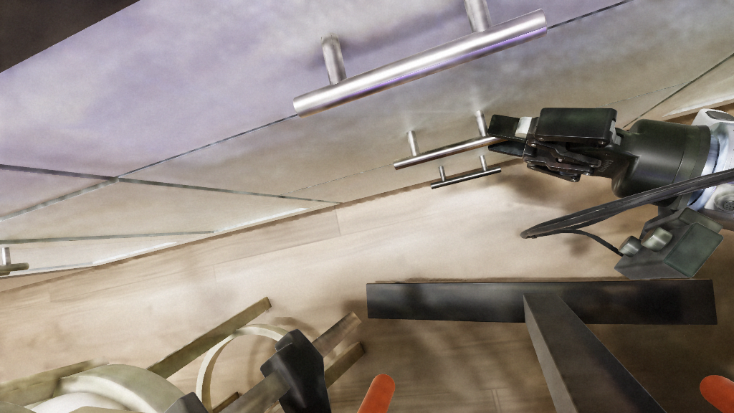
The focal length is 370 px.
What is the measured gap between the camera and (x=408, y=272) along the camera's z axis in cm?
100.1

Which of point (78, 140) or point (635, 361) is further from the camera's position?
point (635, 361)

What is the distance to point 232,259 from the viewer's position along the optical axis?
1.173m

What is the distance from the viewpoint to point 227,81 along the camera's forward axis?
0.738ft

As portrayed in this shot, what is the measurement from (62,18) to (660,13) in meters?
0.346

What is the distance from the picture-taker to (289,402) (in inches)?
9.95

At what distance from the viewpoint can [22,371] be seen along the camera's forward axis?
145.4cm

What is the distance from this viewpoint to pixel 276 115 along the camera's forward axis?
29.3 centimetres

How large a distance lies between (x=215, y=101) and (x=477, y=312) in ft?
2.408

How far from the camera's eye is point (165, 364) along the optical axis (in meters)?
0.734

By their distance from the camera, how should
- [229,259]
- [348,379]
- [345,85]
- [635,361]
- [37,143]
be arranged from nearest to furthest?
[345,85], [37,143], [635,361], [348,379], [229,259]

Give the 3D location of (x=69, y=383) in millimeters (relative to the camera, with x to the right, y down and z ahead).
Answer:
(-441, 264, 552)

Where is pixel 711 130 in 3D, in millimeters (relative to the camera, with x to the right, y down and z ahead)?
(302, -67, 326)

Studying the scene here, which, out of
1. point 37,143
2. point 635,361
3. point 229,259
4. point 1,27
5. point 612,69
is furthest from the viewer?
point 229,259

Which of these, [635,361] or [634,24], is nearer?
[634,24]

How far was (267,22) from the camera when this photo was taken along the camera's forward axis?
0.178 metres

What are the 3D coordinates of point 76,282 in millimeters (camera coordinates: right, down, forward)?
(-1080, 281, 1380)

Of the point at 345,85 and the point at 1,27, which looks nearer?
the point at 1,27

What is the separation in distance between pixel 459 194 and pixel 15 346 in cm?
180.6

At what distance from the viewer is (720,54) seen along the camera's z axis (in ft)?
1.252

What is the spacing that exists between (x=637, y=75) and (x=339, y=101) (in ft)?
1.208

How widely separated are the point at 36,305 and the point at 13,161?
1609mm

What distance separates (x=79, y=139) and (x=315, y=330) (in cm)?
91.6
